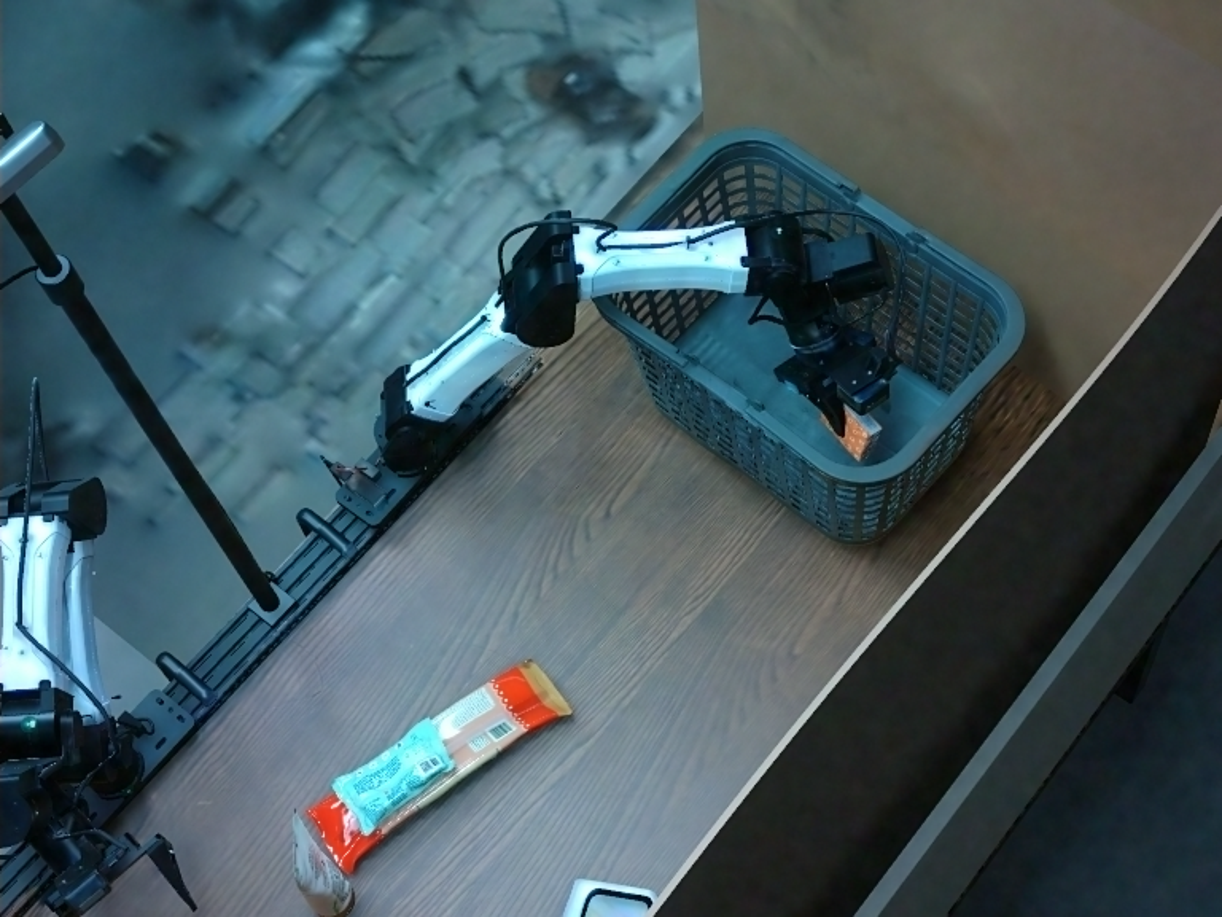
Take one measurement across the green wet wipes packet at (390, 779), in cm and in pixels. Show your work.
Physical size ≈ 12.5 cm
Edges: (349, 808), (443, 744)
Size in the image = √((443 - 349)² + (808 - 744)²) = 114 px
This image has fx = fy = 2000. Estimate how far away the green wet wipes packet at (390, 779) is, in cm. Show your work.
Distance from the camera = focal length · physical size / size in the image = 2000 · 12.5 / 114 = 219.3 cm
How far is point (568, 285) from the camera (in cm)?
203.2
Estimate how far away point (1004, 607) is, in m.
1.685
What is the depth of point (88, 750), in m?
2.108
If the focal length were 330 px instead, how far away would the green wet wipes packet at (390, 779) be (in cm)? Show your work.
Distance from the camera = focal length · physical size / size in the image = 330 · 12.5 / 114 = 36.2 cm
